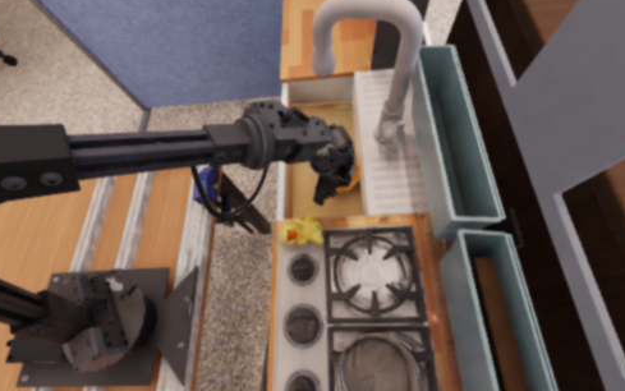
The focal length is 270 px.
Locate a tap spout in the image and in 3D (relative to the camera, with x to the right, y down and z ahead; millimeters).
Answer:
[339,8], at (30, -211, 307)

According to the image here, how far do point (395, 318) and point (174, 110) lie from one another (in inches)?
53.19

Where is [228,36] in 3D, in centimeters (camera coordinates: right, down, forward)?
(-29.6, -55.9, 96.1)

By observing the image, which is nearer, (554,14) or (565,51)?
(565,51)

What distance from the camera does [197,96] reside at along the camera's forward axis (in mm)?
1226

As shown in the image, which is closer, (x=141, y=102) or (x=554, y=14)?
(x=554, y=14)

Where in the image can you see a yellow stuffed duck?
(312,225)

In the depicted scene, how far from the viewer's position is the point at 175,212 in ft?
1.644

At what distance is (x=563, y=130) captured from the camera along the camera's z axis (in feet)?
0.631

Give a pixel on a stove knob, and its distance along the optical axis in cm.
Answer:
(302,332), 36.8 cm

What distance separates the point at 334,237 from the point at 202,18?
89.3 centimetres

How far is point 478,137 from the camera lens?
30.5 cm

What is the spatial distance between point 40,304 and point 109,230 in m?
0.282

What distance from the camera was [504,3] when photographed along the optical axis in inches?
18.64

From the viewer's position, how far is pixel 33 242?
1.677 ft

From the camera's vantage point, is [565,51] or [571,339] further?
[571,339]

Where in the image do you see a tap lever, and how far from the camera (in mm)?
(395,141), 437 mm

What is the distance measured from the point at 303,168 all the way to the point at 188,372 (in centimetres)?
41.6

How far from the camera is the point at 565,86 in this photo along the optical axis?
0.188m

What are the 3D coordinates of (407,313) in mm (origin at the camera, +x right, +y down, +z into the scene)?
(134, 167, 382)

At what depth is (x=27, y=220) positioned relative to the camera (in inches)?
20.93
